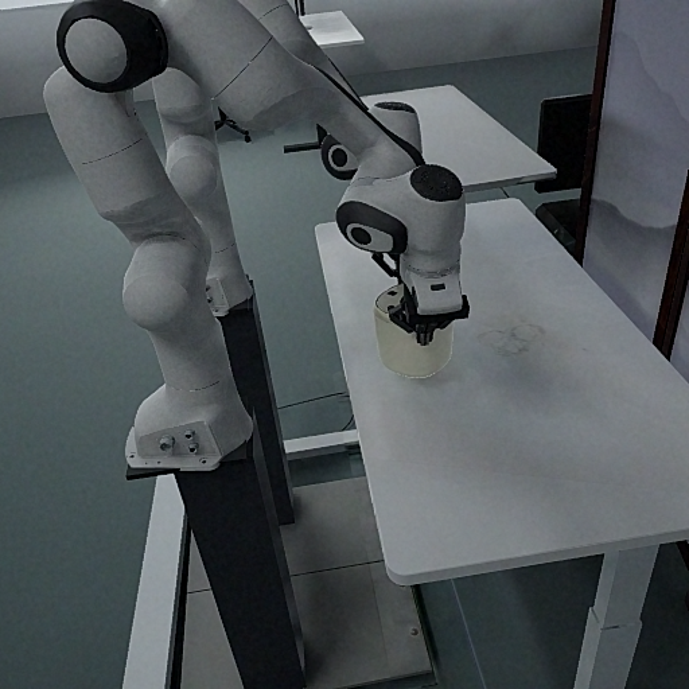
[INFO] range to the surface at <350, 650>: 5.4ft.
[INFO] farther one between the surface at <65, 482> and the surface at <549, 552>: The surface at <65, 482>.
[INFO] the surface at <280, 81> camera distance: 2.7ft.
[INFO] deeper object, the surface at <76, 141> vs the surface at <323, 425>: The surface at <323, 425>.
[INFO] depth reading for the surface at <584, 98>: 8.4ft.
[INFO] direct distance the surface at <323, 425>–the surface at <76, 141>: 5.5ft.
